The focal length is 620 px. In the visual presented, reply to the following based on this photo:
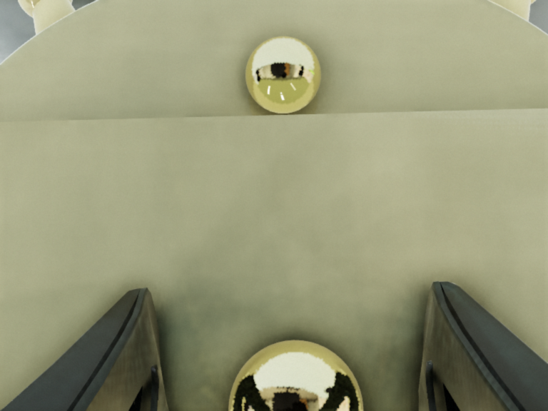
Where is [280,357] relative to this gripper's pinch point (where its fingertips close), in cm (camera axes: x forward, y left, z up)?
(-1.0, 0.1, -0.4)

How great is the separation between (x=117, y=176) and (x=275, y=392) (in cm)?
4.9

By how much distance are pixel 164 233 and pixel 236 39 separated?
0.09m

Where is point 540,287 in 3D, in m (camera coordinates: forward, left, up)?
(0.107, -0.046, -0.014)

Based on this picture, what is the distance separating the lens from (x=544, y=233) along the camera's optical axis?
10.9 cm

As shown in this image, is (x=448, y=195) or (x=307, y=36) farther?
(x=307, y=36)

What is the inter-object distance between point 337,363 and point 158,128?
0.176 ft

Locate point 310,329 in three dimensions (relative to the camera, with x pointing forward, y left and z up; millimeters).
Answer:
(106, -6, -21)

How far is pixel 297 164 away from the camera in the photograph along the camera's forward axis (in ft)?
0.37

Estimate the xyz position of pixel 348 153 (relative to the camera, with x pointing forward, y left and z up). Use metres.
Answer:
(0.113, -0.013, 0.009)

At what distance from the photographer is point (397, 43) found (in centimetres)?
17.9

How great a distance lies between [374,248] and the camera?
10.9cm

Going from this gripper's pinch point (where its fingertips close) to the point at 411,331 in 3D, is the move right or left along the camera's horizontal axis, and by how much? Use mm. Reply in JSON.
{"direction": "right", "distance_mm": 21}

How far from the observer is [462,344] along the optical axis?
0.08 m

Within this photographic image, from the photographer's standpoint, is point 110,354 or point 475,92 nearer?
point 110,354

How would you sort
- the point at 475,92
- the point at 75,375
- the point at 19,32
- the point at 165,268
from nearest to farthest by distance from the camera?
the point at 75,375, the point at 165,268, the point at 475,92, the point at 19,32

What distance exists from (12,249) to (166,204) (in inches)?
1.10

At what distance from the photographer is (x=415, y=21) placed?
0.18m

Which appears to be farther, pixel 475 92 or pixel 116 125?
pixel 475 92

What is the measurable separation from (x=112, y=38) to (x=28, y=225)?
0.09 metres

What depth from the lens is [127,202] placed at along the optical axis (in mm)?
111

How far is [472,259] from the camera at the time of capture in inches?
4.25

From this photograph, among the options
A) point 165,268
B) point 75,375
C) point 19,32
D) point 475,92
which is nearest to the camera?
point 75,375

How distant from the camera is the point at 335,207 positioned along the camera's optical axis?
11.0 centimetres

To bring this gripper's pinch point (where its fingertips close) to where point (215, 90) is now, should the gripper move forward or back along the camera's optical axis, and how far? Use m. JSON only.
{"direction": "forward", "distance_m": 0.076}

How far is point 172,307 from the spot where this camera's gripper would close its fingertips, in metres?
0.02
